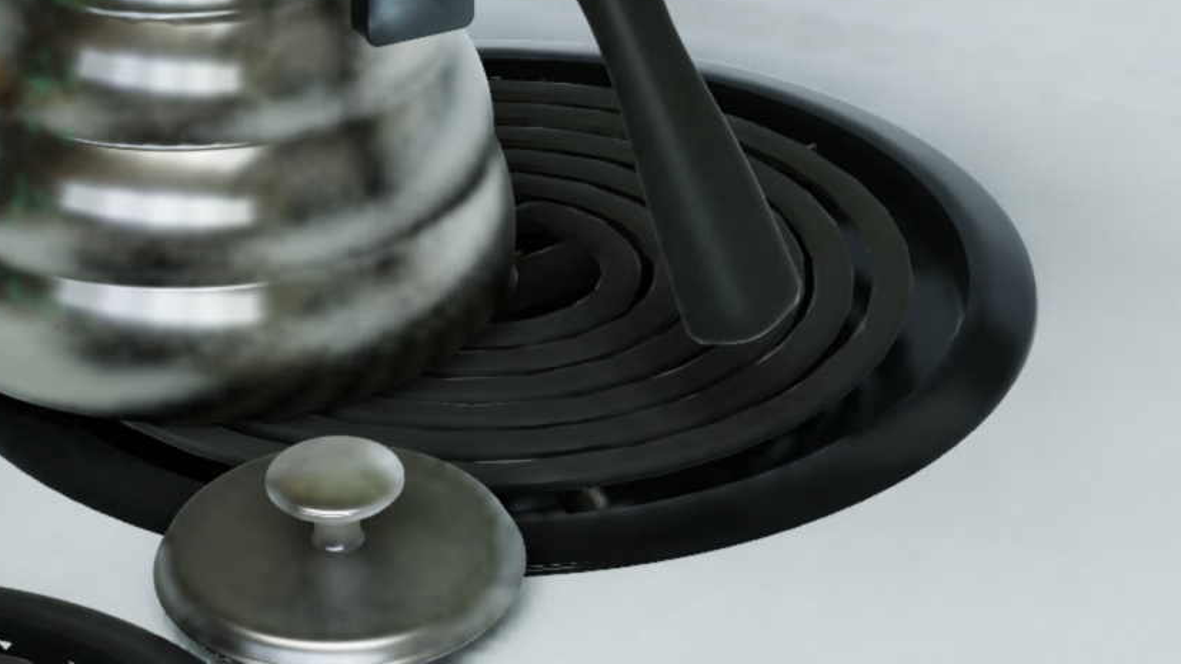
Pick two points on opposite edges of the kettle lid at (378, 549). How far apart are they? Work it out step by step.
Actual size: about 7.4 cm
Opposite edges: (157, 549), (525, 549)
Apparent size = 525 - 157 = 368 px
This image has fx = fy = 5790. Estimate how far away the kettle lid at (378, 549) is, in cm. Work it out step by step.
Depth = focal length * actual size / apparent size = 5790 * 7.4 / 368 = 116.4 cm
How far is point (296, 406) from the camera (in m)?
1.217
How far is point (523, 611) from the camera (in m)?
1.167
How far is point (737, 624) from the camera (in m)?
1.161
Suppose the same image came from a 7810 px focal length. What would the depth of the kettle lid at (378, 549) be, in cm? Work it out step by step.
Depth = focal length * actual size / apparent size = 7810 * 7.4 / 368 = 157.0 cm
